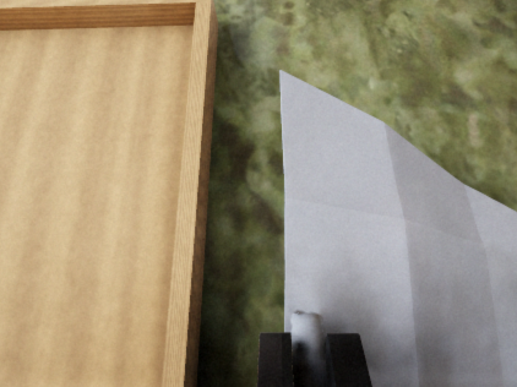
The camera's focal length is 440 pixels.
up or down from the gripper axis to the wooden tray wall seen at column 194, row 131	Up.
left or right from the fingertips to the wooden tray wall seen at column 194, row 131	Left.
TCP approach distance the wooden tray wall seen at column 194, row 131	110 mm.
